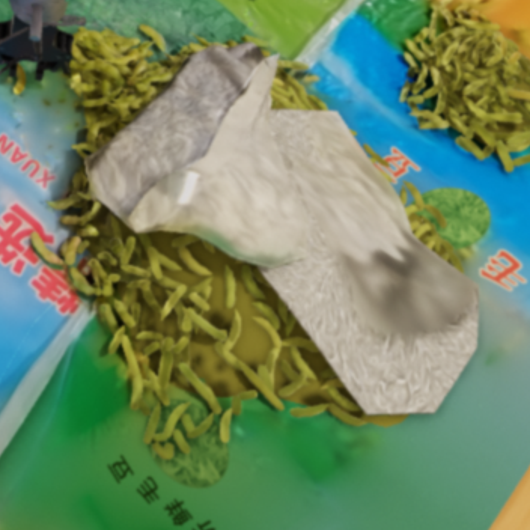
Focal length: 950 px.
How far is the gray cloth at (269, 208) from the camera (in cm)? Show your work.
Physical size ≈ 48.2 cm
Edge pixels: (158, 94), (448, 392)
Apparent size = √((448 - 158)² + (392 - 94)²) = 416 px
Distance = focal length · physical size / apparent size = 950 · 48.2 / 416 = 110.1 cm
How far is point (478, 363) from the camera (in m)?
1.15
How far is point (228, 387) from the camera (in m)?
1.05
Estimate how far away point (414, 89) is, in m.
1.22
